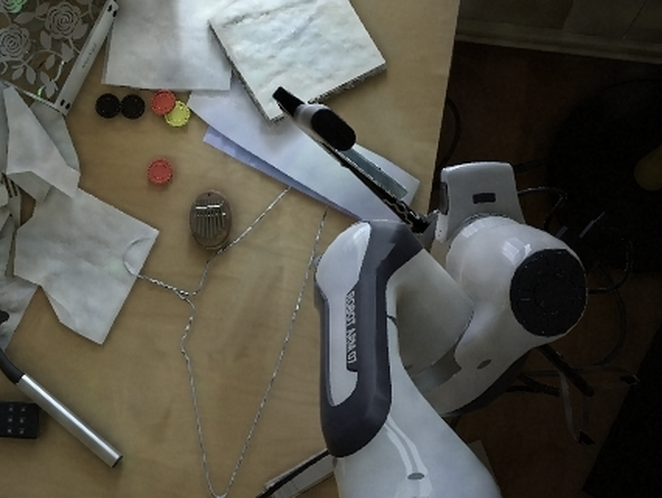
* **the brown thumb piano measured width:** 0.05 m.
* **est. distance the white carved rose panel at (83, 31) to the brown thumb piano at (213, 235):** 0.31 m.
